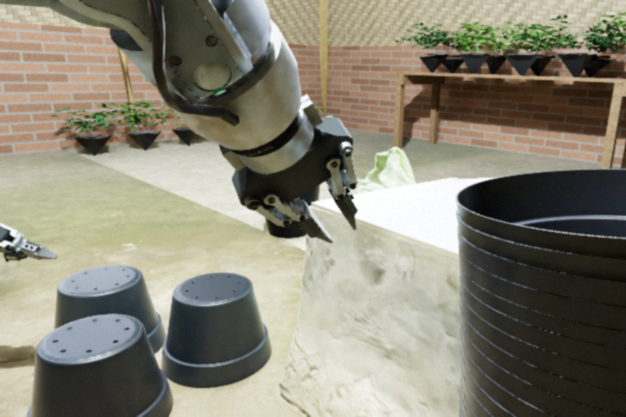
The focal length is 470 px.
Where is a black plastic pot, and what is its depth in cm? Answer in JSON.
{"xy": [203, 346], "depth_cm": 89.7}
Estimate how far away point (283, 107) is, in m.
0.270
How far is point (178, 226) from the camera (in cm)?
179.1
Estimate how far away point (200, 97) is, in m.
0.218
